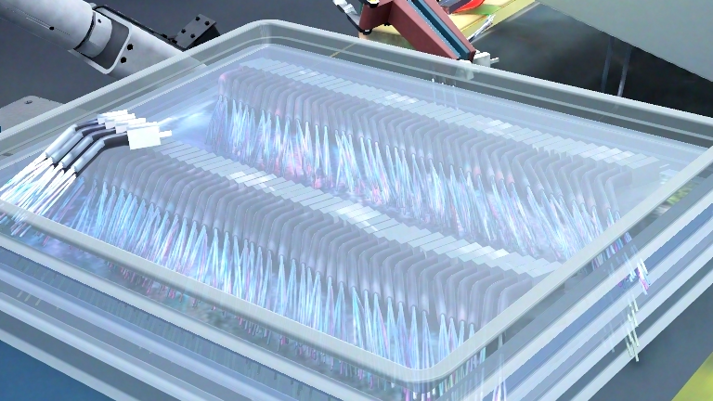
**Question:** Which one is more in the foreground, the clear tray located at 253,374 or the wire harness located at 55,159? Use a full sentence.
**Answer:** Between the clear tray located at 253,374 and the wire harness located at 55,159, the one that comes first in depth is the clear tray.

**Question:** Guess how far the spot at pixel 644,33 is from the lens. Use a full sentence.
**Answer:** Relative to the camera, the spot at pixel 644,33 sits at a depth of 768 millimetres.

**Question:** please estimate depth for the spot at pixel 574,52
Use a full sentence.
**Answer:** The depth of the spot at pixel 574,52 is 978 millimetres.

